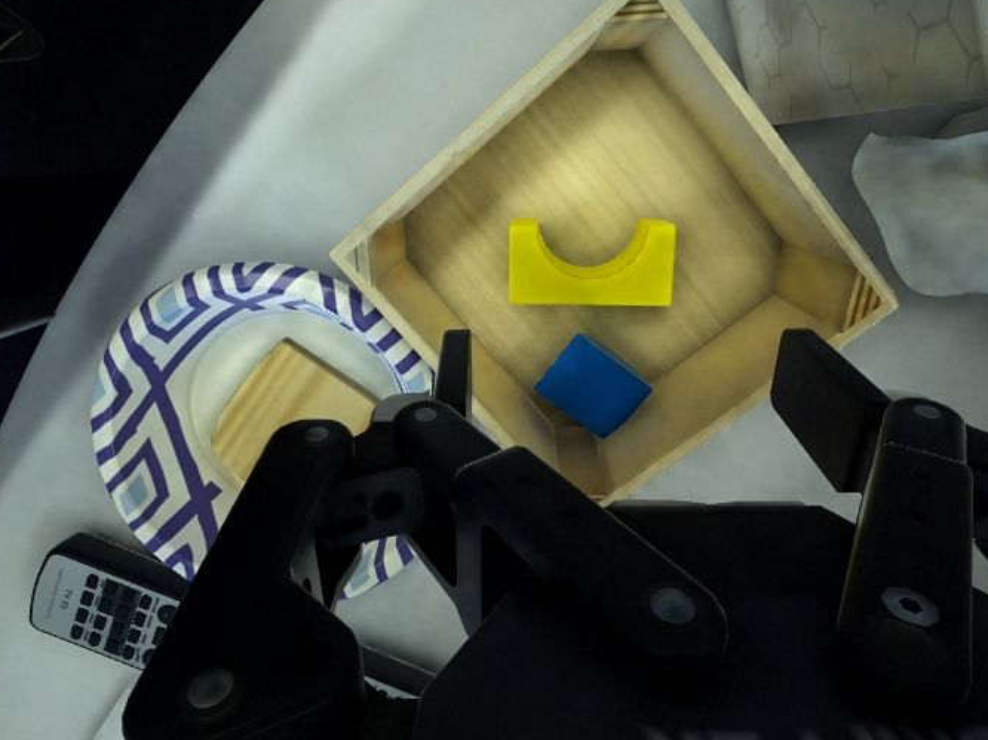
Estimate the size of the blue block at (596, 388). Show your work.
True size: about 3.8 cm
Edges: (557, 357), (630, 415)
Apparent size = sqrt((630 - 557)^2 + (415 - 357)^2) = 93 px
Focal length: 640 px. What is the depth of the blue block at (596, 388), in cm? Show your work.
Distance from the camera = focal length * true size / apparent size = 640 * 3.8 / 93 = 26.2 cm
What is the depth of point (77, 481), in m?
0.31
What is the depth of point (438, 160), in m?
0.20
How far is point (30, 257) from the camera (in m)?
0.45
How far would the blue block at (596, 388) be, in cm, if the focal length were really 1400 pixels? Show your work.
Distance from the camera = focal length * true size / apparent size = 1400 * 3.8 / 93 = 57.2 cm
